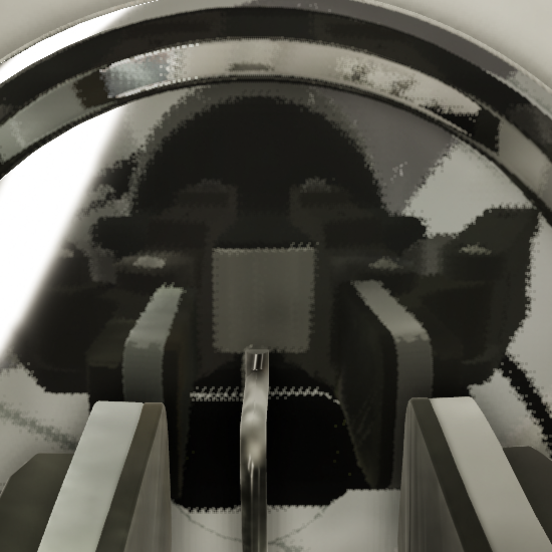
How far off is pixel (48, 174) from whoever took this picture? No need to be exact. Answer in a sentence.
The range from the camera to pixel (48, 174) is 10 cm.
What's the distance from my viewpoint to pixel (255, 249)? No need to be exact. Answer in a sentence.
From the viewpoint of this photo, pixel (255, 249) is 10 cm away.
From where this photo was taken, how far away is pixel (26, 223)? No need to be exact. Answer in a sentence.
The photo places pixel (26, 223) at a depth of 10 cm.
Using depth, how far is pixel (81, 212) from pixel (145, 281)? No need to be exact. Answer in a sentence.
Taking depth into account, pixel (81, 212) and pixel (145, 281) are 1 cm apart.
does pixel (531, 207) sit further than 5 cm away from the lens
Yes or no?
Yes.
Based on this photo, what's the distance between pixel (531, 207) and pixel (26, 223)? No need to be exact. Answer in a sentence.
Between pixel (531, 207) and pixel (26, 223), the distance is 5 cm.
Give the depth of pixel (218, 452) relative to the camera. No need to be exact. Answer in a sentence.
Looking through the camera, pixel (218, 452) is about 11 cm away.
